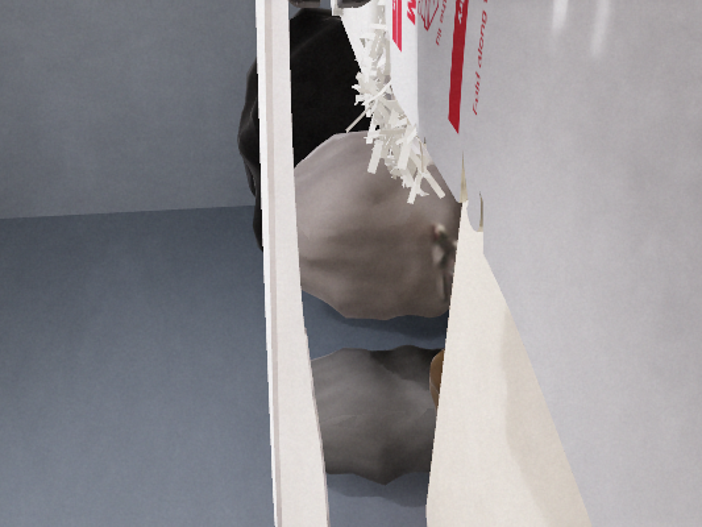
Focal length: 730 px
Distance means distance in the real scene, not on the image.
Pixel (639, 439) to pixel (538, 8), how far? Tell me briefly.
~198 mm
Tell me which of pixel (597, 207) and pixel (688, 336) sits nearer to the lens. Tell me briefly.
Pixel (688, 336), I think.
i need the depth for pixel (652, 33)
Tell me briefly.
About 228 mm.
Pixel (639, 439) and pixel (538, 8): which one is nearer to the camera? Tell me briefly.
Closer: pixel (639, 439)
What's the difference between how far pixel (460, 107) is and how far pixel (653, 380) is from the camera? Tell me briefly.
That's about 267 mm.
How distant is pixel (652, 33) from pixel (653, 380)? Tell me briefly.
108 mm
